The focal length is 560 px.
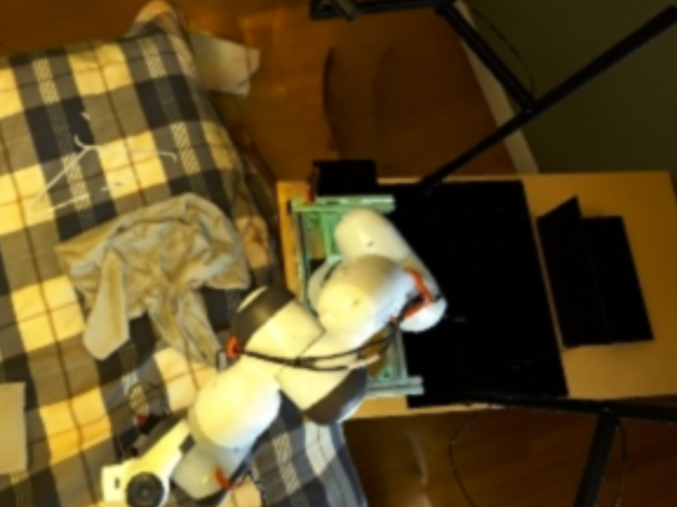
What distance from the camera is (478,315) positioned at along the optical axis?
5.141 feet

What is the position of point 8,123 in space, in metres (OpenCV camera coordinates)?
(-0.890, -0.353, 1.335)

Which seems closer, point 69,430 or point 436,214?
point 69,430

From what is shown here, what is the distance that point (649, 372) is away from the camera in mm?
1685

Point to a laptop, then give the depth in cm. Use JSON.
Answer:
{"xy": [586, 287], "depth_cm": 144.8}

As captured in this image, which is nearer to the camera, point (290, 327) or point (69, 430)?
point (290, 327)

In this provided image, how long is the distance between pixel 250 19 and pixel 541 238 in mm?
1508

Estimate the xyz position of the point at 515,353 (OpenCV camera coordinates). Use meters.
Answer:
(0.426, 0.247, 1.577)

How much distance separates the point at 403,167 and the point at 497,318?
3.285 ft

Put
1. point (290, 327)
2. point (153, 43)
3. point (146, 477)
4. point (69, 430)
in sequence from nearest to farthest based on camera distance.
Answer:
1. point (290, 327)
2. point (146, 477)
3. point (69, 430)
4. point (153, 43)

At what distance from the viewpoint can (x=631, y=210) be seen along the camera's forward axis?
1783mm

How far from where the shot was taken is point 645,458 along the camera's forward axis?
247.0 cm

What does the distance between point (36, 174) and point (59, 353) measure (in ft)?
1.564

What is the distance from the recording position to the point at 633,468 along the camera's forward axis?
2446 millimetres

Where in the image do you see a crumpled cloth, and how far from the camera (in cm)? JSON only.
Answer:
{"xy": [111, 266], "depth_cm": 134.8}

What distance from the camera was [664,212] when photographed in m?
1.814

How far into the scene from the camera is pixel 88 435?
1.287 meters

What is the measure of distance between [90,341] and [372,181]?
850 millimetres

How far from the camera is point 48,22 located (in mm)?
2063
